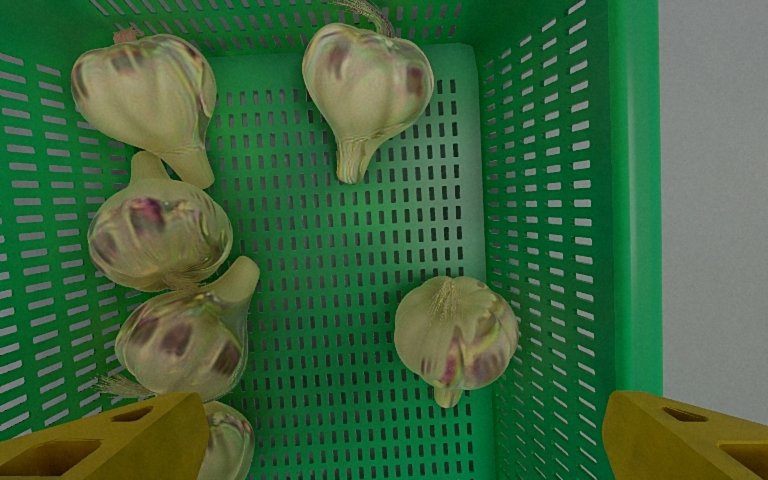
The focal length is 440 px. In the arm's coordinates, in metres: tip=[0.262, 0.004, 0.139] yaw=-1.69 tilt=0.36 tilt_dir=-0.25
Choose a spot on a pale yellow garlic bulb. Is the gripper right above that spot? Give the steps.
Pale yellow garlic bulb: at (392, 96)
Going straight down, the gripper lands at: (388, 277)
Error right in the image ≈ 0.003 m
Error up in the image ≈ 0.091 m
Image right, in the arm's axes = (cos(yaw), sin(yaw)) = (cos(-1.69), sin(-1.69)) = (-0.119, -0.993)
Image up, in the arm's axes = (-sin(yaw), cos(yaw)) = (0.993, -0.119)
Move = error right × image right + error up × image up = 0.003 × (-0.119, -0.993) + 0.091 × (0.993, -0.119) = (0.090, -0.014) m
New position = tip + move = (0.262, 0.004) + (0.090, -0.014) = (0.352, -0.010) m
Length of the move = √(0.090² + (-0.014)²) = 0.091 m
Lined up (within 0.02 m)? 0.091 ≥ 0.02, so no
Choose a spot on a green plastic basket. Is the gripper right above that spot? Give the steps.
Green plastic basket: at (606, 30)
Going straight down, the gripper lands at: (388, 277)
Error right in the image ≈ 0.076 m
Error up in the image ≈ 0.102 m
Image right, in the arm's axes = (cos(yaw), sin(yaw)) = (cos(-1.69), sin(-1.69)) = (-0.119, -0.993)
Image up, in the arm's axes = (-sin(yaw), cos(yaw)) = (0.993, -0.119)
Move = error right × image right + error up × image up = 0.076 × (-0.119, -0.993) + 0.102 × (0.993, -0.119) = (0.092, -0.088) m
New position = tip + move = (0.262, 0.004) + (0.092, -0.088) = (0.354, -0.084) m
Length of the move = √(0.092² + (-0.088)²) = 0.127 m
Lined up (within 0.02 m)? 0.127 ≥ 0.02, so no
